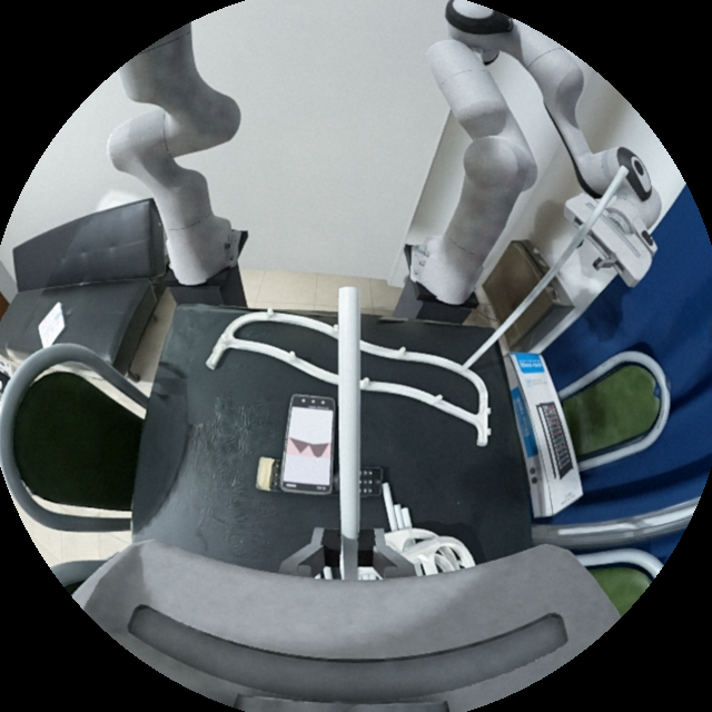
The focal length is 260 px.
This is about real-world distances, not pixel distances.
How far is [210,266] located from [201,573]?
1.867ft

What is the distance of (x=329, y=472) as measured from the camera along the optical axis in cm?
33.7

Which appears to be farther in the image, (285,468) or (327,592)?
(285,468)

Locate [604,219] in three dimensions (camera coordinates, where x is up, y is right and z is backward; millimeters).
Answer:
(250, 455, -262)

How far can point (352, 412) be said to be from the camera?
11.2 cm

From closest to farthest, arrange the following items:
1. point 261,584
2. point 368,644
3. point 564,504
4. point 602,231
point 368,644, point 261,584, point 602,231, point 564,504

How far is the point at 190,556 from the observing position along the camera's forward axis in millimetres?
69

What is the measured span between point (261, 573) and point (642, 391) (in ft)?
3.185

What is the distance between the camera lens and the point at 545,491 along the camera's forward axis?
558mm

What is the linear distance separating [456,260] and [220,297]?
1.752 feet

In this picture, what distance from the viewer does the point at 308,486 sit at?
0.318m

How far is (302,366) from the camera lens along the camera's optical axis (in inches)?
16.95

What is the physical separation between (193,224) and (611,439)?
125.7 cm

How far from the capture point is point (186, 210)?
0.351 meters

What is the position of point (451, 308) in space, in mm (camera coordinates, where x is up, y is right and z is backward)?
(116, 233, -593)

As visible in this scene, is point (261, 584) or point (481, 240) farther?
point (481, 240)

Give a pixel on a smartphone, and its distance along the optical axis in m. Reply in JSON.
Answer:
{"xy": [303, 427], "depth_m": 0.373}

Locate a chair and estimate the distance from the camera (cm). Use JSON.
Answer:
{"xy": [92, 426], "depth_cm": 26.4}

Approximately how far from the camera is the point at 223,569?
0.068 m

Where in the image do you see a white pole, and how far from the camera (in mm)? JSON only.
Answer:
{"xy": [352, 300], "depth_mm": 111}
